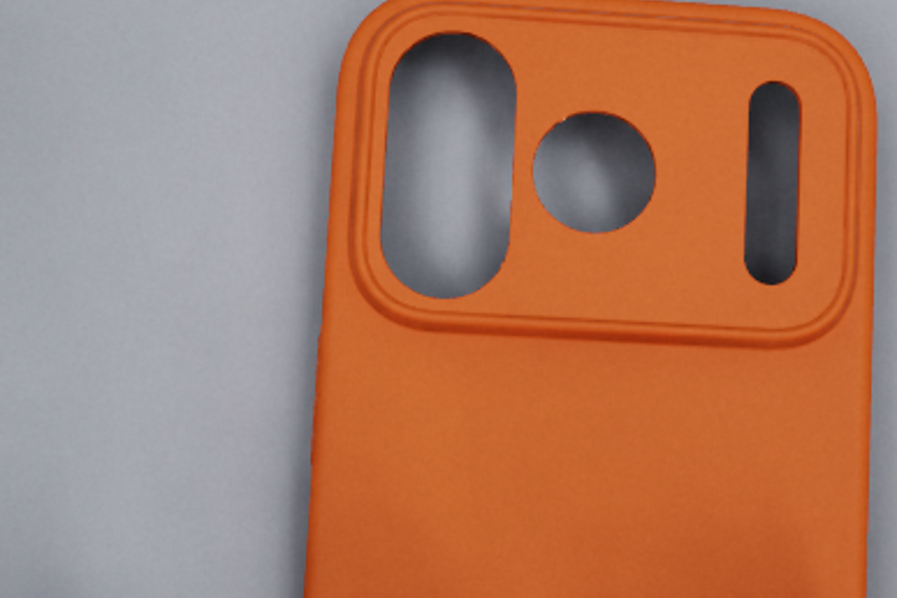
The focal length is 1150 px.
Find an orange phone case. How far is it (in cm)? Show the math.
Pixel: (617, 446)
Edges: (313, 435), (868, 450)
Size in the image = √((868 − 313)² + (450 − 435)²) = 555 px
True size ≈ 7.4 cm
Distance = focal length × true size ÷ size in the image = 1150 × 7.4 ÷ 555 = 15.3 cm
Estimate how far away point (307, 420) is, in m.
0.163
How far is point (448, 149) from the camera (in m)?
0.167
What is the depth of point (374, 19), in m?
0.156
